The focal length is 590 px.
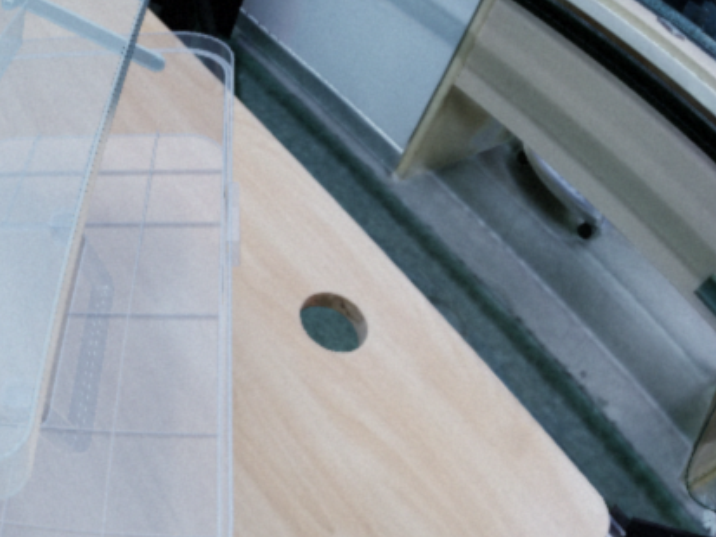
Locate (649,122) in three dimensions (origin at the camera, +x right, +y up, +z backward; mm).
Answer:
(626, 285, -1121)

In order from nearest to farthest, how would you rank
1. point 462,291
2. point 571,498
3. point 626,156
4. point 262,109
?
point 571,498 < point 626,156 < point 462,291 < point 262,109

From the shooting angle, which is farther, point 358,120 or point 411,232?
point 358,120

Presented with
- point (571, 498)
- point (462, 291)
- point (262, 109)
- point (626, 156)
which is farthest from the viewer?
point (262, 109)

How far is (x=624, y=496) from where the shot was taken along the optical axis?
1204 mm

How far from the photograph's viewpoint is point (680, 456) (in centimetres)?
136.3

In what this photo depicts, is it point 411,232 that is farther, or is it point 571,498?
point 411,232

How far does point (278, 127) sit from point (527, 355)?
898mm

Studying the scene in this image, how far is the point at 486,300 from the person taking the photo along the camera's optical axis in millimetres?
1449

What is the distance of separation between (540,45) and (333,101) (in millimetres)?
702

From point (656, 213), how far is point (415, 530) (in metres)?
1.085

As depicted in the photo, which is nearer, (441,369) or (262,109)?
(441,369)

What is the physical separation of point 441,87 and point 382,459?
1245 mm

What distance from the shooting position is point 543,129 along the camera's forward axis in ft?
4.255

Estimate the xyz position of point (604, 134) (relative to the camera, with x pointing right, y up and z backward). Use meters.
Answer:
(0.549, 0.276, -1.201)

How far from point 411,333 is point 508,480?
127mm

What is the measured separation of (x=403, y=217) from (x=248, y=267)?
1156mm

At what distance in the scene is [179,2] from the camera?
1.473 meters

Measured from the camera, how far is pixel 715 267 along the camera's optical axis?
3.668 ft

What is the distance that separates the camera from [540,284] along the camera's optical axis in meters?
1.586

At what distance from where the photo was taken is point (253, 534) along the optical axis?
28.5 centimetres

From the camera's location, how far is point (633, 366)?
1.522m

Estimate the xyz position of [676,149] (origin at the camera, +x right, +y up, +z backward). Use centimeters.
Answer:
(67.7, 22.3, -110.0)
